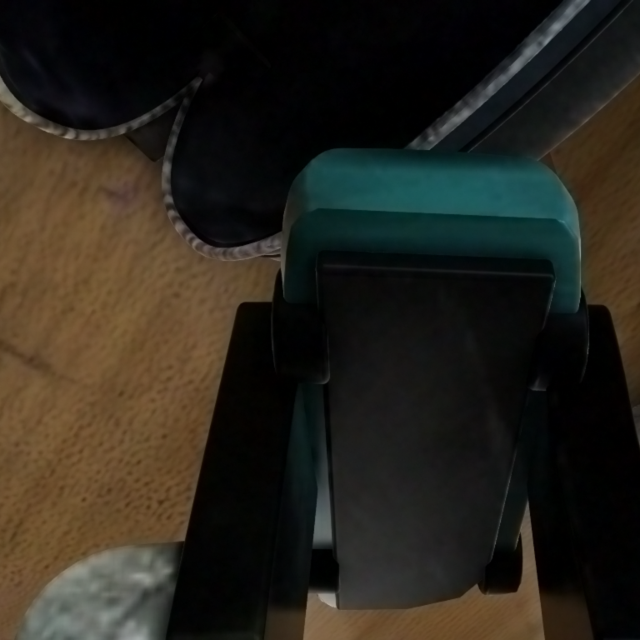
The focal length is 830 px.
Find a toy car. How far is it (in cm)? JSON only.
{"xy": [433, 416], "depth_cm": 8.1}
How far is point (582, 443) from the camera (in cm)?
7.0
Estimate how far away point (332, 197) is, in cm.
6.8
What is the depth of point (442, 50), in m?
0.169
